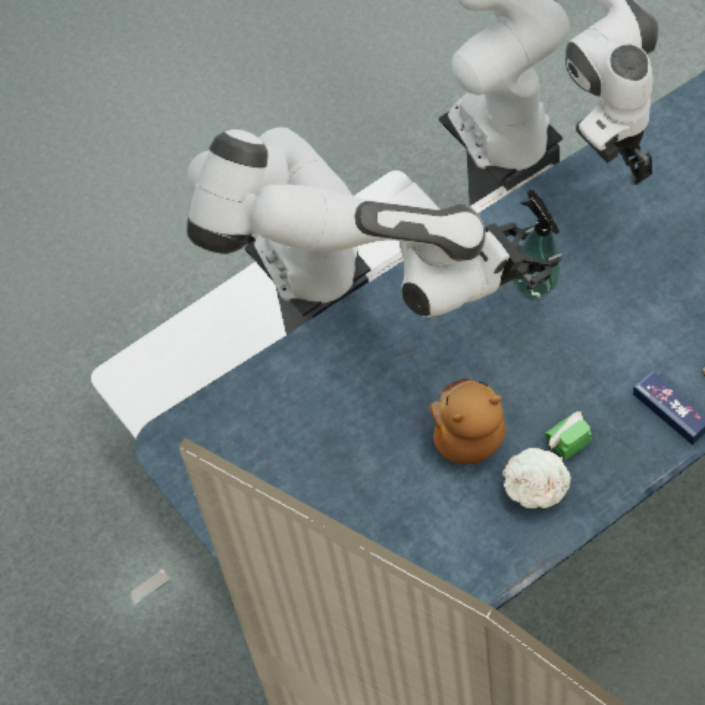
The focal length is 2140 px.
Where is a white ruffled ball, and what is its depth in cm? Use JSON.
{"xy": [525, 479], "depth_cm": 398.5}
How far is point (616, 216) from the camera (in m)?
4.37
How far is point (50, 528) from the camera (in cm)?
488.7
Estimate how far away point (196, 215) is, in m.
3.70
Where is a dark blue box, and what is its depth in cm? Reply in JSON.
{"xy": [664, 394], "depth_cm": 412.9}
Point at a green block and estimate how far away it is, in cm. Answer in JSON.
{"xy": [577, 435], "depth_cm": 406.7}
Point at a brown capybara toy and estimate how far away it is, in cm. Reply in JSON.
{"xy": [454, 414], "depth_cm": 397.1}
